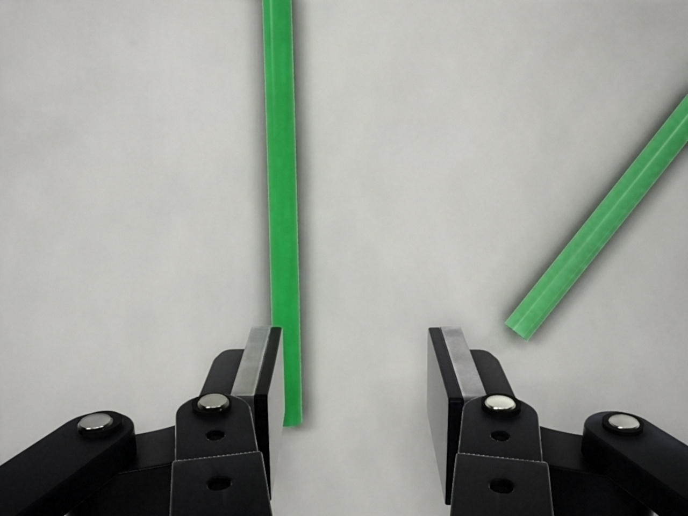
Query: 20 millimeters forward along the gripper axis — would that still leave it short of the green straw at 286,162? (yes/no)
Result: yes
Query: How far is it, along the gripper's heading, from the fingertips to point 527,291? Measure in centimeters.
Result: 4.7 centimeters
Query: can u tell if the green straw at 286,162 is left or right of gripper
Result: left
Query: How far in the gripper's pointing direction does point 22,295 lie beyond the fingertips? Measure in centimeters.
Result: 4.5 centimeters
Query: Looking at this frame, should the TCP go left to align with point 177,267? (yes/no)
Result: yes
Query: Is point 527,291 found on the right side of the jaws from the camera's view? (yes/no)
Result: yes
